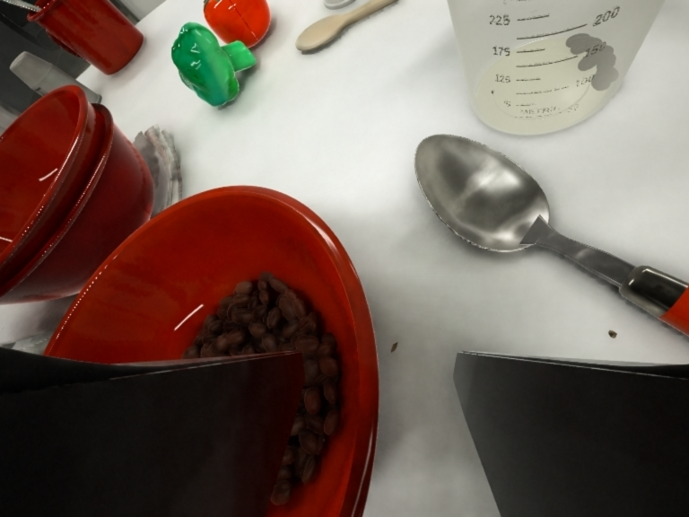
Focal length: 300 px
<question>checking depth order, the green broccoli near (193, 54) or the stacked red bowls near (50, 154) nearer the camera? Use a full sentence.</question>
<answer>Between the green broccoli near (193, 54) and the stacked red bowls near (50, 154), the one closer to the camera is the green broccoli.</answer>
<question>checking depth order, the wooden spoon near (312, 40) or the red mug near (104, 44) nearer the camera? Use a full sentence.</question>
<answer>Between the wooden spoon near (312, 40) and the red mug near (104, 44), the one closer to the camera is the wooden spoon.</answer>
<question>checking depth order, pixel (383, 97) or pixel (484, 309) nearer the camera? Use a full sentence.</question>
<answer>Between pixel (383, 97) and pixel (484, 309), the one closer to the camera is pixel (484, 309).</answer>
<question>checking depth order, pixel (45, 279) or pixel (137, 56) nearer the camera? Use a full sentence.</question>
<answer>Between pixel (45, 279) and pixel (137, 56), the one closer to the camera is pixel (45, 279).</answer>
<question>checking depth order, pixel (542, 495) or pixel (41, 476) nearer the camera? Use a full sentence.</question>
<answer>Between pixel (542, 495) and pixel (41, 476), the one closer to the camera is pixel (41, 476).</answer>
